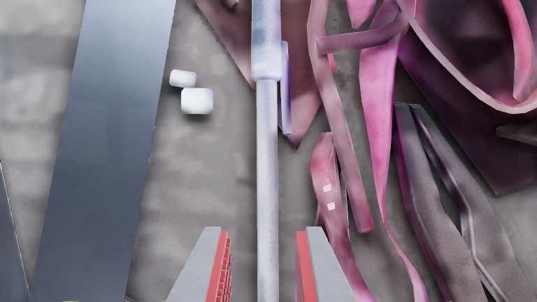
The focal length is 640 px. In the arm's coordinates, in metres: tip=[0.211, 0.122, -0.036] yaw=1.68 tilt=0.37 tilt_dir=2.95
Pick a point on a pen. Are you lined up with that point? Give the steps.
Pen: pixel (270, 245)
Going straight down, the gripper lands at: (253, 262)
Error right in the picture: about 0.005 m
Error up in the picture: about 0.007 m
Picture right, in the arm's axes = (cos(yaw), sin(yaw)) = (cos(1.68), sin(1.68)) = (-0.109, 0.994)
Picture up, in the arm's axes = (-sin(yaw), cos(yaw)) = (-0.994, -0.109)
Move = error right * picture right + error up * picture up = 0.005 * (-0.109, 0.994) + 0.007 * (-0.994, -0.109) = (-0.008, 0.004) m
Target = tip + move = (0.211, 0.122) + (-0.008, 0.004) = (0.203, 0.126) m
Length of the move = sqrt((-0.008)^2 + 0.004^2) = 0.009 m
Lined up (within 0.02 m)? 0.009 < 0.02, so yes
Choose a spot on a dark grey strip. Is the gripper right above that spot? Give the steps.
Dark grey strip: pixel (487, 253)
Going straight down, the gripper lands at: (253, 262)
Error right in the picture: about 0.079 m
Error up in the picture: about 0.003 m
Picture right, in the arm's axes = (cos(yaw), sin(yaw)) = (cos(1.68), sin(1.68)) = (-0.109, 0.994)
Picture up, in the arm's axes = (-sin(yaw), cos(yaw)) = (-0.994, -0.109)
Move = error right * picture right + error up * picture up = 0.079 * (-0.109, 0.994) + 0.003 * (-0.994, -0.109) = (-0.012, 0.078) m
Target = tip + move = (0.211, 0.122) + (-0.012, 0.078) = (0.199, 0.200) m
Length of the move = sqrt((-0.012)^2 + 0.078^2) = 0.079 m
Lined up (within 0.02 m)? 0.079 >= 0.02, so no
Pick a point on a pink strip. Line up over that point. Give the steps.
Pink strip: pixel (378, 94)
Going straight down, the gripper lands at: (253, 262)
Error right in the picture: about 0.041 m
Error up in the picture: about 0.057 m
Picture right, in the arm's axes = (cos(yaw), sin(yaw)) = (cos(1.68), sin(1.68)) = (-0.109, 0.994)
Picture up, in the arm's axes = (-sin(yaw), cos(yaw)) = (-0.994, -0.109)
Move = error right * picture right + error up * picture up = 0.041 * (-0.109, 0.994) + 0.057 * (-0.994, -0.109) = (-0.061, 0.035) m
Target = tip + move = (0.211, 0.122) + (-0.061, 0.035) = (0.150, 0.157) m
Length of the move = sqrt((-0.061)^2 + 0.035^2) = 0.070 m
Lined up already (within 0.02 m)? 0.070 >= 0.02, so no
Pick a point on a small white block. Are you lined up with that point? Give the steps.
Small white block: pixel (193, 102)
Going straight down, the gripper lands at: (253, 262)
Error right in the picture: about -0.021 m
Error up in the picture: about 0.055 m
Picture right, in the arm's axes = (cos(yaw), sin(yaw)) = (cos(1.68), sin(1.68)) = (-0.109, 0.994)
Picture up, in the arm's axes = (-sin(yaw), cos(yaw)) = (-0.994, -0.109)
Move = error right * picture right + error up * picture up = -0.021 * (-0.109, 0.994) + 0.055 * (-0.994, -0.109) = (-0.052, -0.027) m
Target = tip + move = (0.211, 0.122) + (-0.052, -0.027) = (0.159, 0.095) m
Length of the move = sqrt((-0.052)^2 + (-0.027)^2) = 0.059 m
Lined up (within 0.02 m)? 0.059 >= 0.02, so no
